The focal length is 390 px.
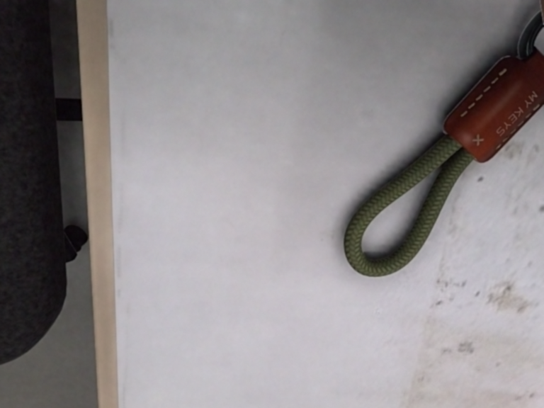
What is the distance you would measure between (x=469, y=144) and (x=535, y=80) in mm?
30

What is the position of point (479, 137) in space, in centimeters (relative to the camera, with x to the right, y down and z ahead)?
(7.6, -2.5, 14.4)

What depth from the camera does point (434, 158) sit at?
148mm

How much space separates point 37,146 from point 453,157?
34.8 centimetres

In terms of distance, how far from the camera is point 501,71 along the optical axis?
139 mm

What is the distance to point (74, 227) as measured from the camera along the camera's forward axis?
2.604 feet

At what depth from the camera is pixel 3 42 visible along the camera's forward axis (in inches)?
12.30

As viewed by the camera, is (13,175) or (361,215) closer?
(361,215)

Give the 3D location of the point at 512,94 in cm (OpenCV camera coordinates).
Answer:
(8.6, -3.9, 14.0)

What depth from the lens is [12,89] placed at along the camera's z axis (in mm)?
325

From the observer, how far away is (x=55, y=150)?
0.386m

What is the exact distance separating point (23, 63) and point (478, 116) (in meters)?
0.348

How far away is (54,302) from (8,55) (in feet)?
0.798

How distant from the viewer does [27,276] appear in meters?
0.377

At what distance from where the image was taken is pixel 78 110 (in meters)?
0.634

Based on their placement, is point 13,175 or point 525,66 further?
point 13,175

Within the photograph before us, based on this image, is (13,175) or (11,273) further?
(11,273)

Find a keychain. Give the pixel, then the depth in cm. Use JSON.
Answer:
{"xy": [506, 88], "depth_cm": 13.9}
